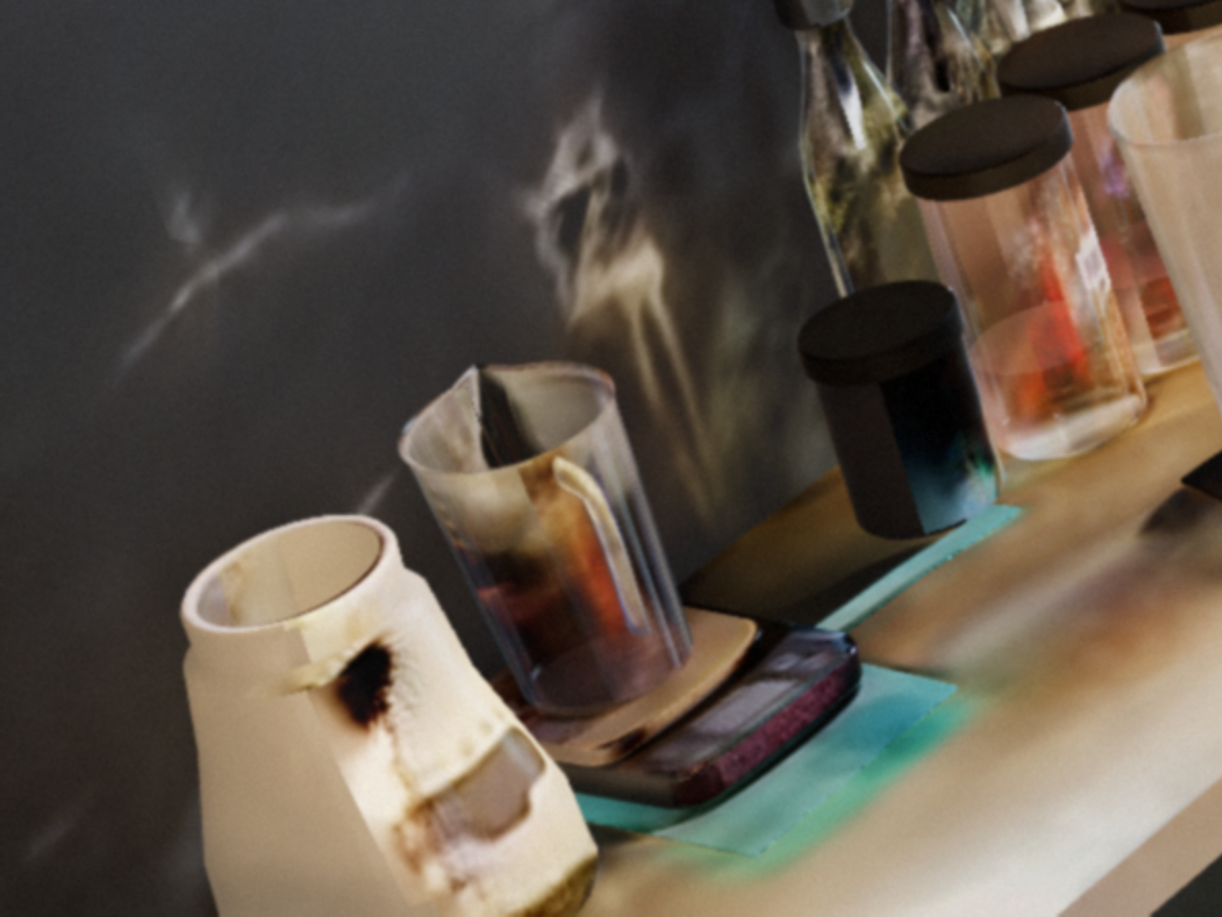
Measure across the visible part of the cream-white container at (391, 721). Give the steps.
Physical size ≈ 15.4 cm
Edge pixels: (196, 743), (508, 709)
Apparent size = √((508 - 196)² + (743 - 709)²) = 314 px
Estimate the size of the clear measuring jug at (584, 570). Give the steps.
Physical size ≈ 19.5 cm
Edge pixels: (479, 364), (648, 694)
Apparent size = √((648 - 479)² + (694 - 364)²) = 371 px
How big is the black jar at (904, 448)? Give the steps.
Physical size ≈ 8.3 cm
Edge pixels: (840, 469), (988, 423)
Apparent size = √((988 - 840)² + (469 - 423)²) = 155 px
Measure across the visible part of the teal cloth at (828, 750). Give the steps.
Physical size ≈ 17.1 cm
Edge pixels: (644, 834), (947, 697)
Apparent size = √((947 - 644)² + (834 - 697)²) = 333 px
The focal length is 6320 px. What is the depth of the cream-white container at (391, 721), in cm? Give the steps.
Distance from the camera = focal length × physical size / apparent size = 6320 × 15.4 / 314 = 310.0 cm
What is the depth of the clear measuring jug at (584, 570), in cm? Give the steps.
Distance from the camera = focal length × physical size / apparent size = 6320 × 19.5 / 371 = 332.2 cm
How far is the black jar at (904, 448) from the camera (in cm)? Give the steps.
Distance from the camera = focal length × physical size / apparent size = 6320 × 8.3 / 155 = 338.4 cm
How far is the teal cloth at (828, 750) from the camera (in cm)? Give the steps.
Distance from the camera = focal length × physical size / apparent size = 6320 × 17.1 / 333 = 324.5 cm
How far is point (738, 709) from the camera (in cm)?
320.5
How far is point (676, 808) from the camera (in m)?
3.170
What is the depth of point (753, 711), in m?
3.198
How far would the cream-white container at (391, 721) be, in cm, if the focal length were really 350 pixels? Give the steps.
Distance from the camera = focal length × physical size / apparent size = 350 × 15.4 / 314 = 17.2 cm
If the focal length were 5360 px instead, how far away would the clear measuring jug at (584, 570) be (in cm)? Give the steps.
Distance from the camera = focal length × physical size / apparent size = 5360 × 19.5 / 371 = 281.7 cm
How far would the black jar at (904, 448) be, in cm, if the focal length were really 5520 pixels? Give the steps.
Distance from the camera = focal length × physical size / apparent size = 5520 × 8.3 / 155 = 295.6 cm
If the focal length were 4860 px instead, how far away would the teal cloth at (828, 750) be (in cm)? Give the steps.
Distance from the camera = focal length × physical size / apparent size = 4860 × 17.1 / 333 = 249.6 cm
